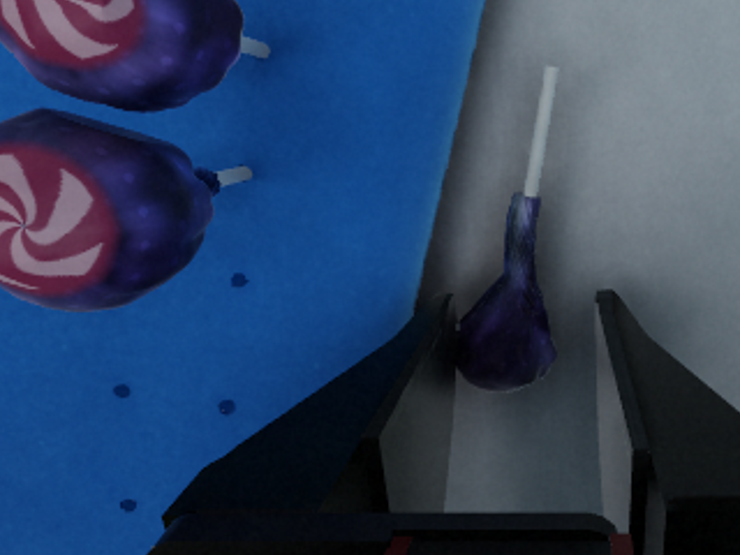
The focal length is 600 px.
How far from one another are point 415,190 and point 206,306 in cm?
5.8

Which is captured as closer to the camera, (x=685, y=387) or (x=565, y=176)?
(x=685, y=387)

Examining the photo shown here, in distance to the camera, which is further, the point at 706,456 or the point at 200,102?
the point at 200,102

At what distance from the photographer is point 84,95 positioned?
0.307 ft

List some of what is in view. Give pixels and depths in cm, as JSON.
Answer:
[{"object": "purple lollipop", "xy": [519, 334], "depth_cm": 14.1}]

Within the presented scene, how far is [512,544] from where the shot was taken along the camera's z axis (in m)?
0.075

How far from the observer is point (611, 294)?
139 millimetres

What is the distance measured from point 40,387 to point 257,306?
0.055m

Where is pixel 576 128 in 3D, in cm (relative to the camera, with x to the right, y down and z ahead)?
(5.4, -3.9, 14.7)

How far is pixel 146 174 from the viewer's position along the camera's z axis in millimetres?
92

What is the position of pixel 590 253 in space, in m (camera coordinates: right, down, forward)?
(0.061, -0.006, 0.155)

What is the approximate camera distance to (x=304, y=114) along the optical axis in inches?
5.86

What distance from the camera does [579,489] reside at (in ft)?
0.569

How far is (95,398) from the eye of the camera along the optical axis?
177 millimetres

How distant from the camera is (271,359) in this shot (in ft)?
0.545

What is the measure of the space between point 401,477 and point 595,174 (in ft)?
0.296

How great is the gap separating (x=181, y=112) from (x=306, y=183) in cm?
3.0
